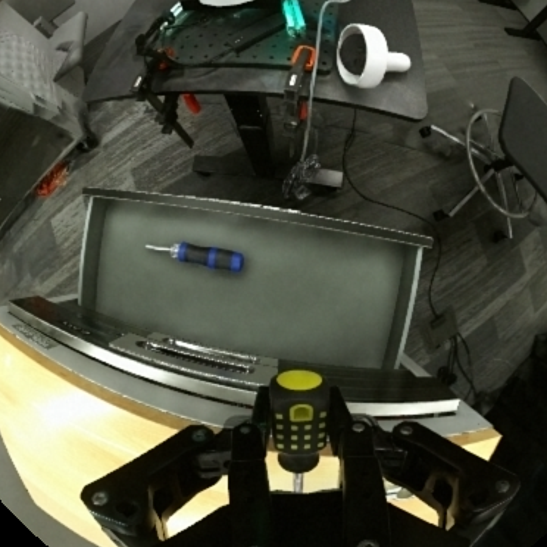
(1) How far does the stool seen at (x=530, y=130) sit from the white vr controller seen at (x=362, y=65)? Tell me briefly.
Solution: Straight line: 778 millimeters.
(2) How far apart are the yellow black screwdriver seen at (x=308, y=418) and the drawer seen at (x=233, y=375) in real space, point to point? Tell me briefly.
Solution: 174 millimeters
(3) which is nearer, the white vr controller seen at (x=362, y=65) or the surface at (x=460, y=363)
Answer in a sentence.
Solution: The white vr controller seen at (x=362, y=65) is the nearer one.
(4) The drawer seen at (x=233, y=375) — depth? Tell me briefly.
Solution: 267 millimeters or so.
